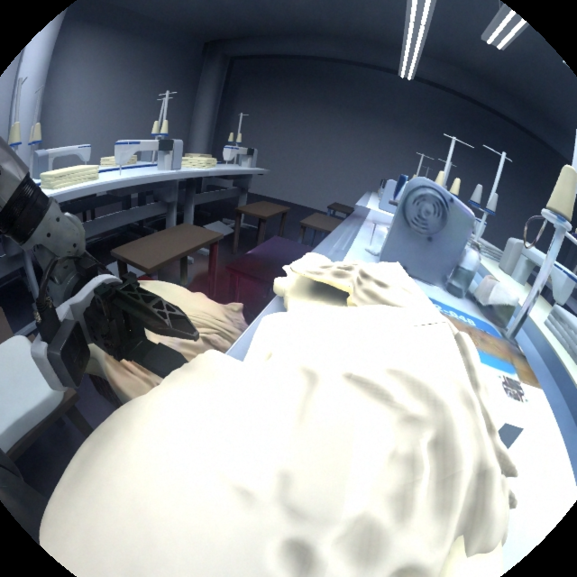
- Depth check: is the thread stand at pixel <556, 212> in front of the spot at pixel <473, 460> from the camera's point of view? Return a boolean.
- false
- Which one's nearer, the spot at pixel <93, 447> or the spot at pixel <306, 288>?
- the spot at pixel <93, 447>
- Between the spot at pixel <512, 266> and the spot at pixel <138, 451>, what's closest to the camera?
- the spot at pixel <138, 451>
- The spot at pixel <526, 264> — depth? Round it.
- approximately 88 centimetres
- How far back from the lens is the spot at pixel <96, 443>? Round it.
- approximately 11 centimetres
